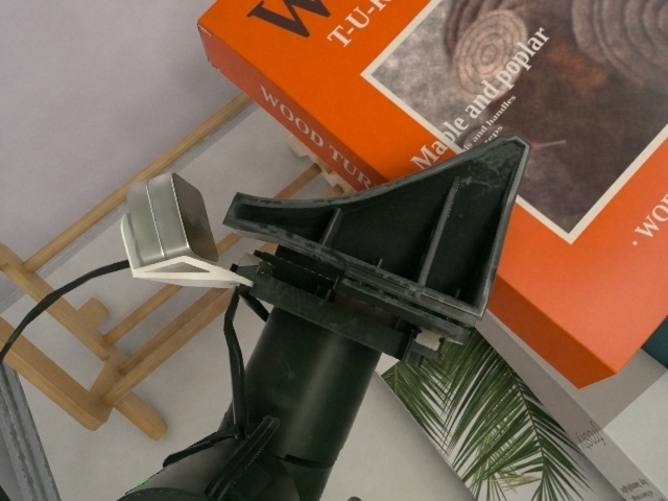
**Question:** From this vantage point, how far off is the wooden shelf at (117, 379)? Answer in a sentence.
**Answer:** I'd say 48.1 centimeters.

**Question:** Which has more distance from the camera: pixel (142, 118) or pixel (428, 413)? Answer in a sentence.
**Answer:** Pixel (142, 118) is more distant.

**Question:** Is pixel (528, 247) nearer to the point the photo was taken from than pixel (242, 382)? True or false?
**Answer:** False

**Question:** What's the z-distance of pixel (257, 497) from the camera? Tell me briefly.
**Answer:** Depth: 13.5 centimeters.

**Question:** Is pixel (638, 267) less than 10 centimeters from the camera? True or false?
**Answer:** False

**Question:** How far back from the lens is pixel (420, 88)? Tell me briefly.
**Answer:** Around 22.2 centimeters.

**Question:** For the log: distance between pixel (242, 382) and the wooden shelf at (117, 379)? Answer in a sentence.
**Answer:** I get 38.9 centimeters.

